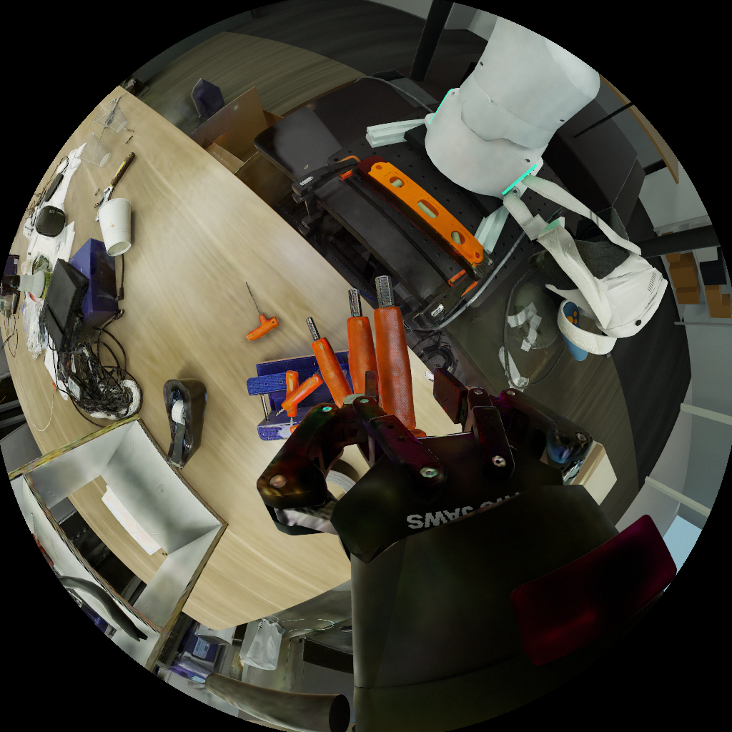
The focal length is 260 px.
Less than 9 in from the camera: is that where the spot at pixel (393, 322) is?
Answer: Yes.
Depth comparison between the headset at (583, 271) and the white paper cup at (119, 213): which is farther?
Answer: The white paper cup, I'd say.
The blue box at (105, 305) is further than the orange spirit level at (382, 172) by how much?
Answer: By about 2.0 in.
